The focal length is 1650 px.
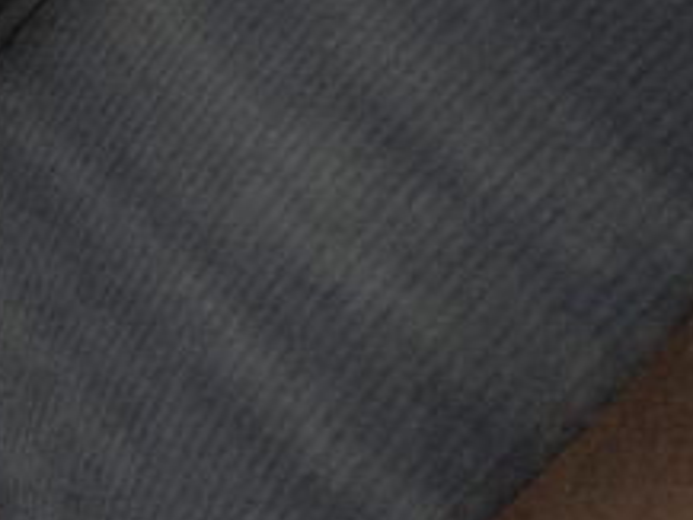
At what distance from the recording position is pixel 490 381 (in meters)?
0.125

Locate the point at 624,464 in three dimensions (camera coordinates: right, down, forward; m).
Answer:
(0.027, 0.020, 0.160)

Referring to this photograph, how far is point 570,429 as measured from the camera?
0.121 meters

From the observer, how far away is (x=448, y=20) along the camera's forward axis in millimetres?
135

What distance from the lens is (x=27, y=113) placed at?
0.555 ft

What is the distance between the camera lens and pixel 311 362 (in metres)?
0.137

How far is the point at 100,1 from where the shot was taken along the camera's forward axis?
0.533ft

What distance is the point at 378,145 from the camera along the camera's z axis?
0.445 ft

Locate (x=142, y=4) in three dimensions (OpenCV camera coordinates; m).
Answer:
(-0.020, -0.025, 0.158)

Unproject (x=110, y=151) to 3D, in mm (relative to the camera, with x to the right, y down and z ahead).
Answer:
(-23, -10, 158)

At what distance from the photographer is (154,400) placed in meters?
0.153

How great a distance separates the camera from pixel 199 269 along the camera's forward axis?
148 mm
